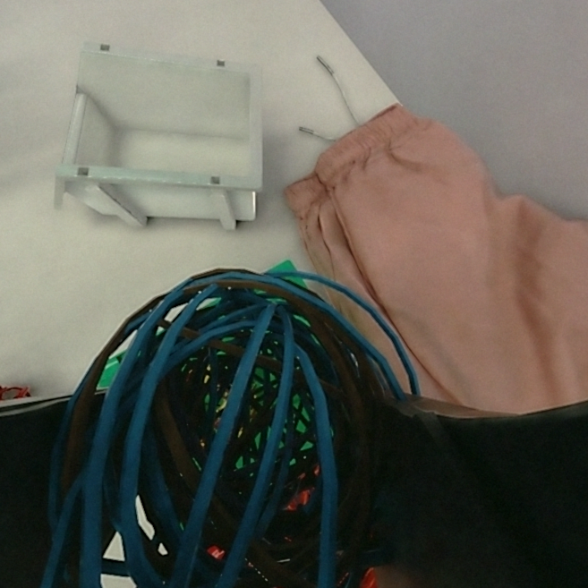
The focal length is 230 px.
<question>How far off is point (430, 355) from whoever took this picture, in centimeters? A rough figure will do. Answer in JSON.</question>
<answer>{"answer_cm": 23}</answer>
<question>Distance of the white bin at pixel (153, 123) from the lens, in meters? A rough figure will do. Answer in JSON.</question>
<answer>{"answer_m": 0.24}</answer>
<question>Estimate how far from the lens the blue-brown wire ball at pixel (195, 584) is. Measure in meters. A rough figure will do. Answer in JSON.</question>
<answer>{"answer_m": 0.05}</answer>
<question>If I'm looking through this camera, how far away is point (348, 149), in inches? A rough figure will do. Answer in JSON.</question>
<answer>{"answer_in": 10}</answer>
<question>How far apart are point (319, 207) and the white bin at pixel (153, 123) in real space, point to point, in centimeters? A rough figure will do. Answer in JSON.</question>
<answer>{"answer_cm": 20}</answer>
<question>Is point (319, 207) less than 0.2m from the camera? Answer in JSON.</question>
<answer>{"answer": false}</answer>
